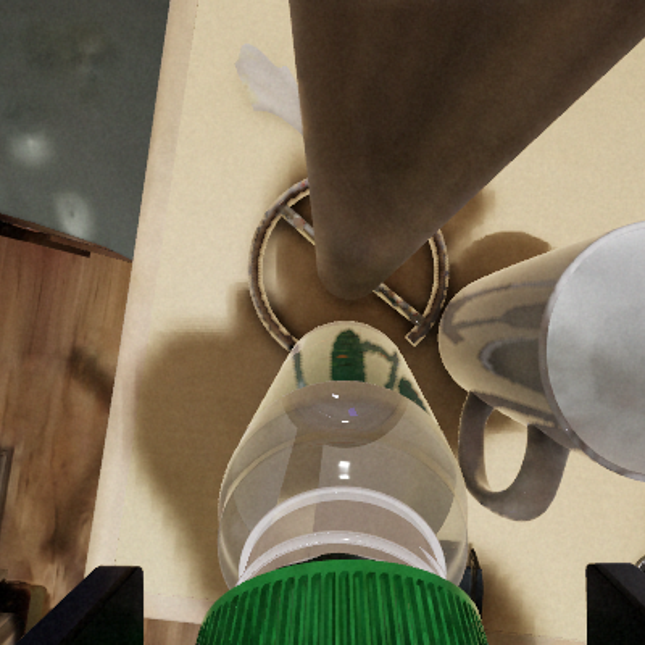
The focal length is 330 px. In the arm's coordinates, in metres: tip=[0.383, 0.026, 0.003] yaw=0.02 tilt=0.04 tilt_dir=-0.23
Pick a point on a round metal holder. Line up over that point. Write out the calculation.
Round metal holder: pixel (300, 223)
Where the gripper would land: (360, 566)
Offset right in the image ~ -0.027 m
Offset up in the image ~ 0.116 m
Image right, in the arm's axes = (cos(yaw), sin(yaw)) = (cos(0.02), sin(0.02)) = (1.000, 0.020)
Image up, in the arm's axes = (-sin(yaw), cos(yaw)) = (-0.020, 1.000)
Move = offset right * image right + offset up * image up = -0.027 * (1.000, 0.020) + 0.116 * (-0.020, 1.000) = (-0.029, 0.115) m
Target = tip + move = (0.383, 0.026) + (-0.029, 0.115) = (0.354, 0.141) m
Distance to move = sqrt((-0.029)**2 + 0.115**2) = 0.119 m
Lined up already (within 0.02 m)? 0.119 >= 0.02, so no
